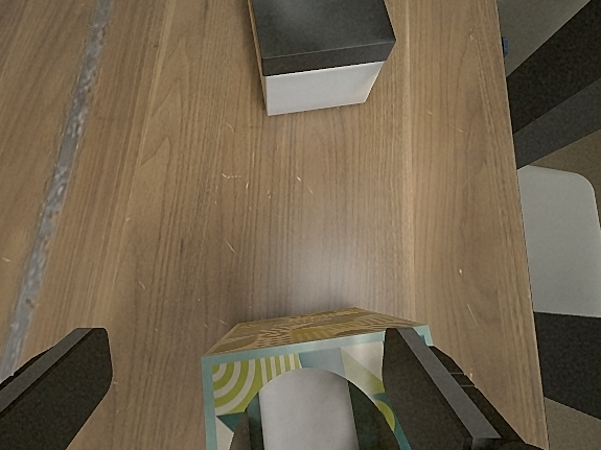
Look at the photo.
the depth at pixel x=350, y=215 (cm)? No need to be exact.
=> It's about 29 centimeters away.
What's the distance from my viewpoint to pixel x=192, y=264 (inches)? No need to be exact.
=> Pixel x=192, y=264 sits about 10 inches away.
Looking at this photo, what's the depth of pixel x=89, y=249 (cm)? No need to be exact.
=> I'd estimate 26 centimeters.
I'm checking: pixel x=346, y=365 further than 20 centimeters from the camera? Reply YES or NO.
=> NO.
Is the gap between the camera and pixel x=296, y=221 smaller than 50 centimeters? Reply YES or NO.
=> YES.
